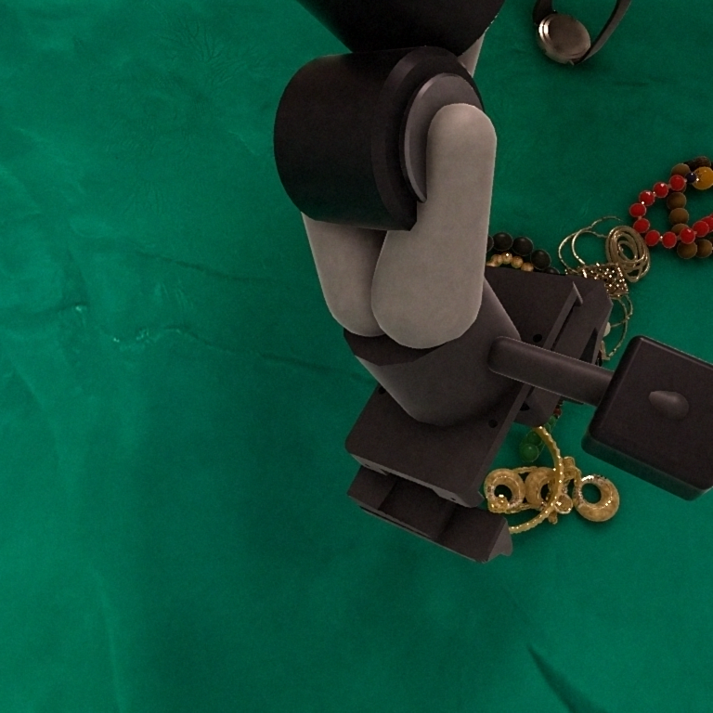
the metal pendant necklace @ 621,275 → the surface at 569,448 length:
11 centimeters
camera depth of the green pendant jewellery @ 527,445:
44 centimeters
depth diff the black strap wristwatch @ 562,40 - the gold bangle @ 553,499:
12 centimeters
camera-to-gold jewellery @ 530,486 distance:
43 centimeters
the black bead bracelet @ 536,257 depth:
47 centimeters
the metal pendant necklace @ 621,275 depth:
47 centimeters
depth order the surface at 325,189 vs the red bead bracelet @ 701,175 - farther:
the red bead bracelet @ 701,175
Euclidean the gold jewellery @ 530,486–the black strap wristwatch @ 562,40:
31 centimeters
